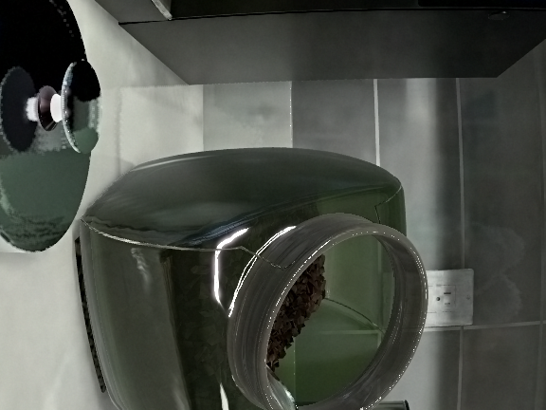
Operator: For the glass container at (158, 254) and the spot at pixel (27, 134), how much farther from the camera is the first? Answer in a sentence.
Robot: Depth difference is 0.053 metres.
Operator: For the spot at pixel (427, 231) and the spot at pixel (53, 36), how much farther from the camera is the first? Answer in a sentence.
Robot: Depth difference is 0.431 metres.
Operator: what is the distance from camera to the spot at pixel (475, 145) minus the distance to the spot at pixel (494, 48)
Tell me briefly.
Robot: 0.208 metres behind.
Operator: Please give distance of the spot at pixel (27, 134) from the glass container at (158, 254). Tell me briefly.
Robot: Looks like 0.088 metres.
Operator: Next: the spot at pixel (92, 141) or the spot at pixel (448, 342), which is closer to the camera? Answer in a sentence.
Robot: The spot at pixel (92, 141) sits closer.
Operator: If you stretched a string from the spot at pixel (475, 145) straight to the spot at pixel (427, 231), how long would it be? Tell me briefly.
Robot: Best guess: 0.117 metres.
